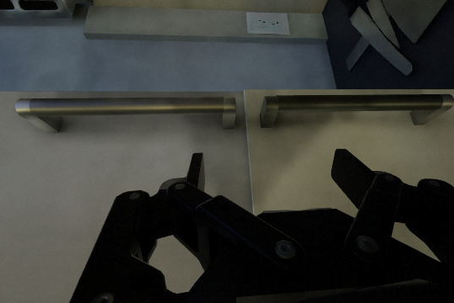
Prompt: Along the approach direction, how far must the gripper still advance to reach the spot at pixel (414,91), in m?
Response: That'd be 0.096 m.

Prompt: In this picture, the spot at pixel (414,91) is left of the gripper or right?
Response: That's right.

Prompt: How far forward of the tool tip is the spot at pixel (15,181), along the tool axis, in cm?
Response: Roughly 3.5 cm.

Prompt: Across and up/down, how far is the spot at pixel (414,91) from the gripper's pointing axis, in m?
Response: Move 0.179 m right and 0.025 m up.

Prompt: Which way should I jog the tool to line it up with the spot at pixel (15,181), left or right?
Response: Left, I think.

